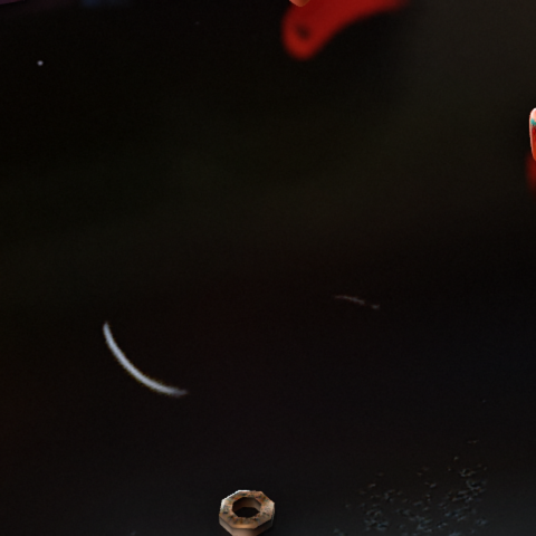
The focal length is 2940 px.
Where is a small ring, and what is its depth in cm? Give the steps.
Location: (258, 524)
Edge pixels: (220, 513), (274, 513)
Apparent size = 274 - 220 = 54 px
True size ≈ 1.1 cm
Distance = focal length × true size / apparent size = 2940 × 1.1 / 54 = 59.9 cm
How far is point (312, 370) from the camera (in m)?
0.653
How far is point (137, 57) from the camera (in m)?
0.743
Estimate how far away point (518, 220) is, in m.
0.692
